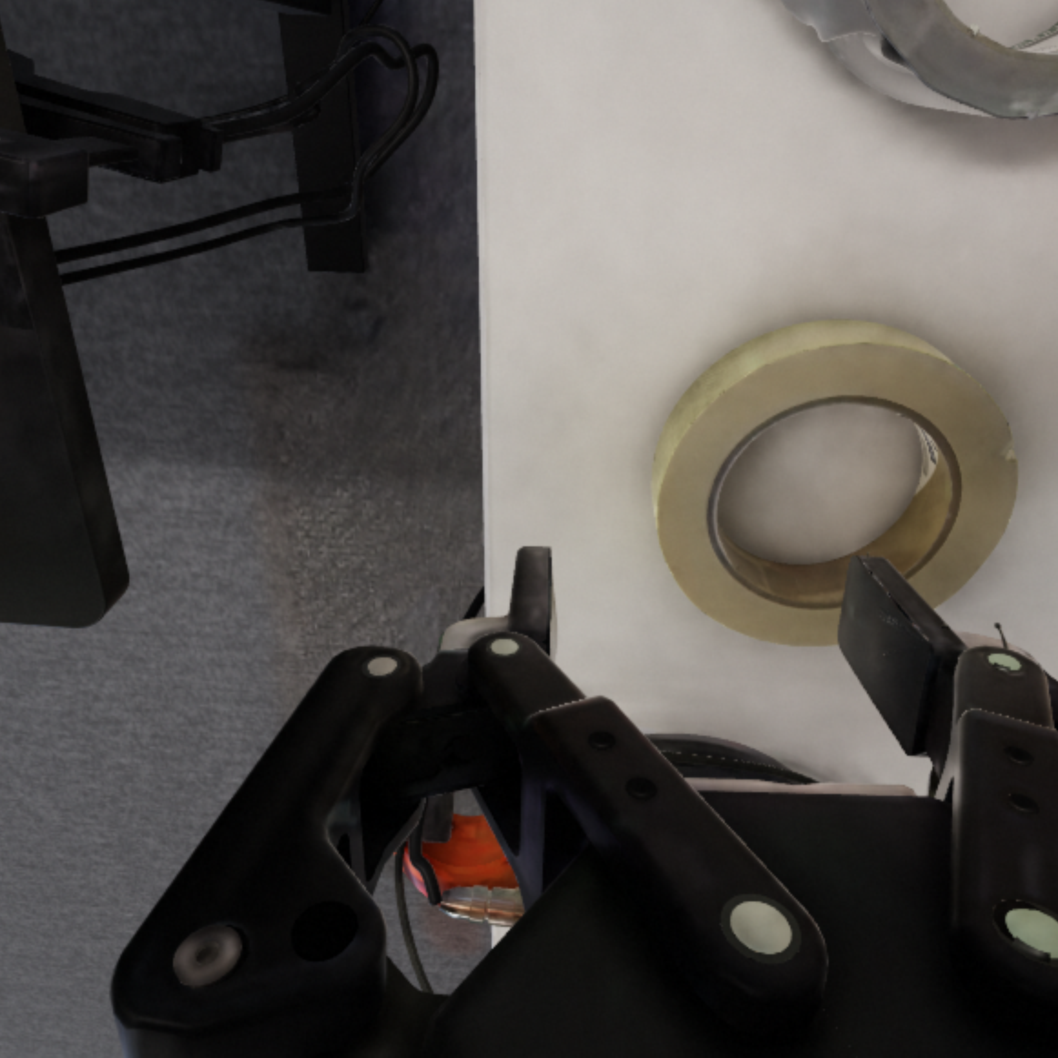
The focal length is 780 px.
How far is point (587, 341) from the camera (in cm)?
26.5
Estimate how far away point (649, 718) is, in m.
0.343
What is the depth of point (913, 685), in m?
0.133
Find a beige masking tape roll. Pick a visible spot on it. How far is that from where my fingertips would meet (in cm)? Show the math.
Where the fingertips would meet: pixel (688, 579), depth ≈ 17.1 cm
Beige masking tape roll: pixel (773, 607), depth ≈ 28.1 cm
Ahead = object depth - fingertip depth = 28.1 - 17.1 = 11.0 cm
Right of the fingertips ≈ 5.3 cm
Down from the fingertips ≈ 2.5 cm
Distance = √(ahead² + right² + down²) = √(11.0² + 5.3² + 2.5²) = 12.5 cm
